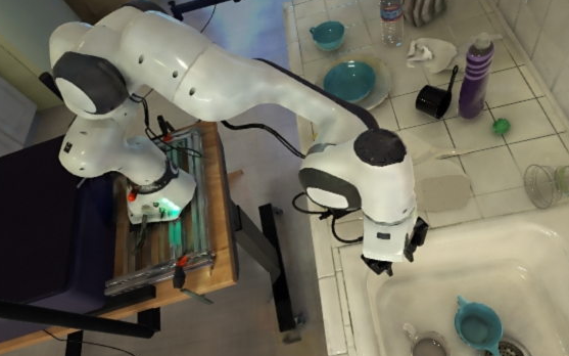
The real-world distance between the clear cup at pixel (541,181) and the crumpled white napkin at pixel (430,55) is approximately 44.6 centimetres.
From where the picture was taken, the clear cup at pixel (541,181) is about 81.0 centimetres away.
In camera coordinates, the blue cup at pixel (484,335) has a depth of 89.1 centimetres.
The z-distance from the camera to the purple soap bottle at pixel (482,65) is 79.0 centimetres.
